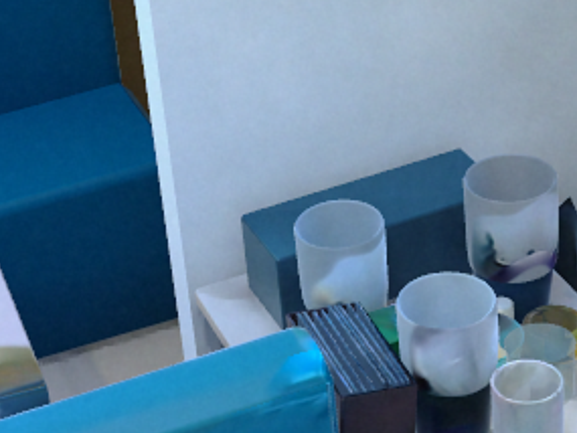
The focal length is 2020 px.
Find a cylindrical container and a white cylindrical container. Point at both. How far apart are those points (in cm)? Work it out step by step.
Cylindrical container: pixel (505, 211), depth ≈ 310.5 cm
White cylindrical container: pixel (529, 429), depth ≈ 287.0 cm
Offset across the image ≈ 31.3 cm
Depth offset = 310.5 - 287.0 = 23.5 cm
Total distance = √(offset across the image² + depth offset²) = √(31.3² + 23.5²) = 39.1 cm
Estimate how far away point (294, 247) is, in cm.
324.3
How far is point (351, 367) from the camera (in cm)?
293.6
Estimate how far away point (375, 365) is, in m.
2.93
